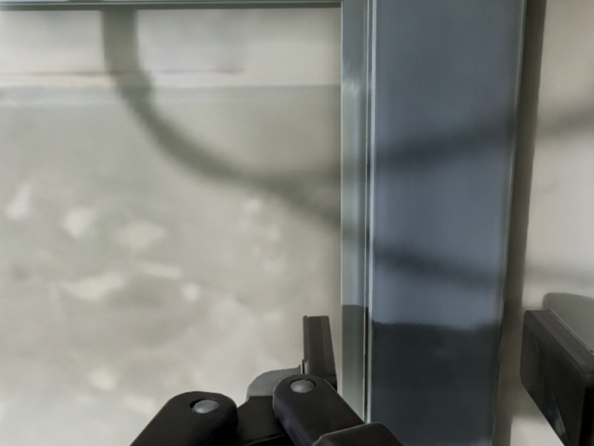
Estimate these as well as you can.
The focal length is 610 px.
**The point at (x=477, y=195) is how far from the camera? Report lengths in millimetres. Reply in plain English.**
The z-distance from the camera to the point at (x=477, y=195) is 154 millimetres.

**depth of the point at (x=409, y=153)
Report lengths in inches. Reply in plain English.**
The camera sees the point at (x=409, y=153) at a depth of 6.0 inches.

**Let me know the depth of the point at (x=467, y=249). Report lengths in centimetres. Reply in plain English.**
The camera is separated from the point at (x=467, y=249) by 15.8 centimetres.

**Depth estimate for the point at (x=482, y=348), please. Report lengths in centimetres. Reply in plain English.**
The distance from the camera to the point at (x=482, y=348) is 16.5 centimetres.

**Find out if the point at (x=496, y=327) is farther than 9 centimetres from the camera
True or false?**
True.

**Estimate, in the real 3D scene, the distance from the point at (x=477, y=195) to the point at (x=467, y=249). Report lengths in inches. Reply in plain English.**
The distance from the point at (x=477, y=195) to the point at (x=467, y=249) is 0.6 inches.

